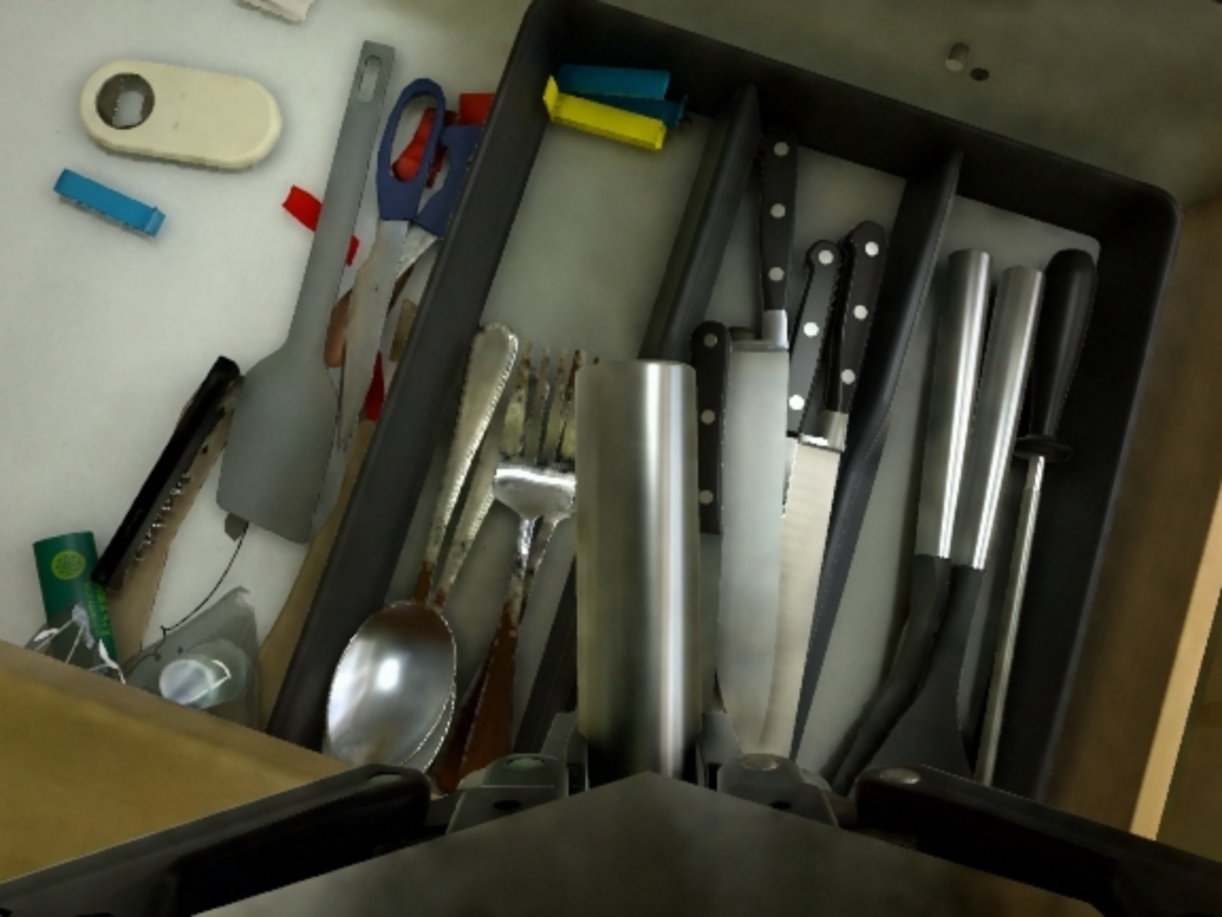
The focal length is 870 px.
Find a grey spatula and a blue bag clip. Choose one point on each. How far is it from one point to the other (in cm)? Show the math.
Grey spatula: pixel (291, 381), depth ≈ 44.3 cm
Blue bag clip: pixel (580, 81), depth ≈ 44.6 cm
Gap in the image plane ≈ 21.4 cm
Depth gap = 44.6 − 44.3 = 0.3 cm
Total distance = √(gap in the image plane² + depth gap²) = √(21.4² + 0.3²) = 21.4 cm
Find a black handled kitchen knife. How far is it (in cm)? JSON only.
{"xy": [868, 262], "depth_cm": 43.7}
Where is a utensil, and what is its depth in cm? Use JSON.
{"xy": [970, 266], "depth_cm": 43.5}
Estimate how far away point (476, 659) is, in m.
0.43
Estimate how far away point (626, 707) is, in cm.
14.1
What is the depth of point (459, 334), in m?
0.43
